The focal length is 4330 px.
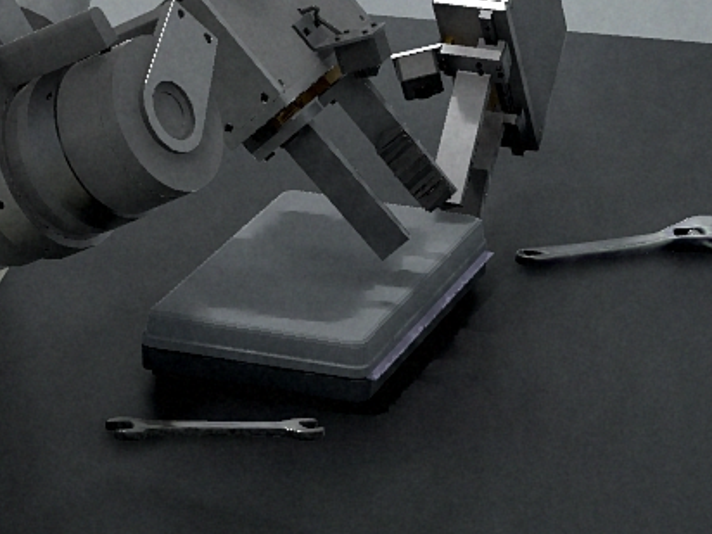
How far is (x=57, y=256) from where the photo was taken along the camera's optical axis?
2.06m

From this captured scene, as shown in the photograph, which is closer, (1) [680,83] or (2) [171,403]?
(2) [171,403]

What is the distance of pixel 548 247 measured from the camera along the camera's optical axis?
2.52m

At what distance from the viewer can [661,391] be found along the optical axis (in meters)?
2.31

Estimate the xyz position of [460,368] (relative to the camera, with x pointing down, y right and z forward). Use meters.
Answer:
(0.055, 0.056, 2.326)

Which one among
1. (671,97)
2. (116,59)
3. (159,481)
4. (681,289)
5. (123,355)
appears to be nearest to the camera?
(116,59)

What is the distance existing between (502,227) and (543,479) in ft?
1.35

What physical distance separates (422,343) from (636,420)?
15.3cm

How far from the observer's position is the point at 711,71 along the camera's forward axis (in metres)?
2.92

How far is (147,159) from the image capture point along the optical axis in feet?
6.57

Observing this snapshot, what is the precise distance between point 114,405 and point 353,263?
0.19 metres

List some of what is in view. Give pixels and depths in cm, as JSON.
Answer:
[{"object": "grey tool case", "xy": [265, 289], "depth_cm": 231.7}, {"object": "silver adjustable wrench", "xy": [692, 228], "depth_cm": 255.3}, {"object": "silver open end wrench", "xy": [294, 431], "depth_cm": 221.0}]

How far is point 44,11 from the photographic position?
2138 mm

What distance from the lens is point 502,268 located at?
2.49m

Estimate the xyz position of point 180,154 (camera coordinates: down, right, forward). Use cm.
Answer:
(-5.2, -8.2, 202.2)

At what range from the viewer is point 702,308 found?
2.44 m

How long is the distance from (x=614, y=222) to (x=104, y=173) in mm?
640

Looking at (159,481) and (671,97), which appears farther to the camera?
(671,97)
